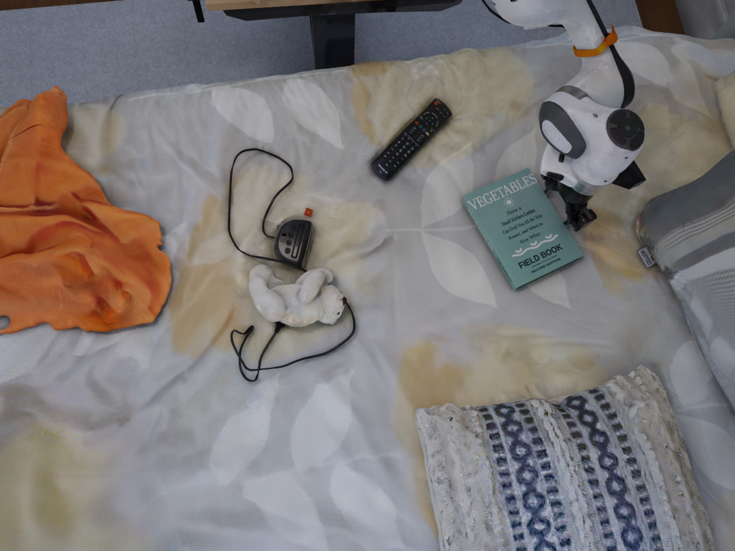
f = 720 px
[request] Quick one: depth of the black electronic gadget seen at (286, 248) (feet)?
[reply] 4.6
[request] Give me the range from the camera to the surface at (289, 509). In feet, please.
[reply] 4.3
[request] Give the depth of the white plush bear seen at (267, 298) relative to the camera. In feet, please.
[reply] 4.4
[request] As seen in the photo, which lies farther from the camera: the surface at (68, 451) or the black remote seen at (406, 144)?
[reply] black remote seen at (406, 144)
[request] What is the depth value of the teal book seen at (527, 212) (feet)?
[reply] 4.8
